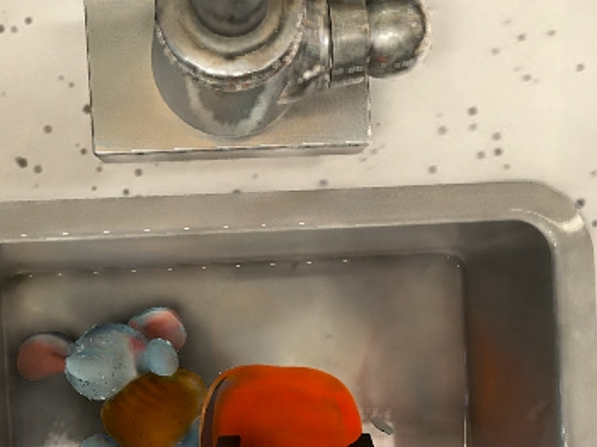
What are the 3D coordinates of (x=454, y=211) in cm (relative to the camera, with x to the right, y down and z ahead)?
(5.5, -0.4, 23.5)

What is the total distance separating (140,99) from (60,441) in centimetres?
16.3

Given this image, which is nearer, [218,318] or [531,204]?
[531,204]

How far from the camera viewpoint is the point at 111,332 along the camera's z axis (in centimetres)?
26.2

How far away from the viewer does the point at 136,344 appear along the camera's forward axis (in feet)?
0.861

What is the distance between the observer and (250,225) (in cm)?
22.7

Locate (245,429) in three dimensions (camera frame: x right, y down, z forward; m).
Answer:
(-0.014, 0.054, 0.168)

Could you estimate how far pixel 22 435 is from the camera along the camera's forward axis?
27.9 cm

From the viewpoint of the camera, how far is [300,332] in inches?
11.61

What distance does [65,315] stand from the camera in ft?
0.930

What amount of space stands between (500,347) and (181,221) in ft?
0.472

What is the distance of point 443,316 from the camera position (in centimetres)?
30.2

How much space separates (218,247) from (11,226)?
0.076 m

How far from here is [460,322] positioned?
302mm

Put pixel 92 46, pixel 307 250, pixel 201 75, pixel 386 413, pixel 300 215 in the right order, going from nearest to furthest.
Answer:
1. pixel 201 75
2. pixel 92 46
3. pixel 300 215
4. pixel 307 250
5. pixel 386 413

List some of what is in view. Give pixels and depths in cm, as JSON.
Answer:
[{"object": "tap lever", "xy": [373, 39], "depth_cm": 18.3}]

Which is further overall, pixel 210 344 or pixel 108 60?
pixel 210 344

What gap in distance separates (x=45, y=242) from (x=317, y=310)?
0.409 ft
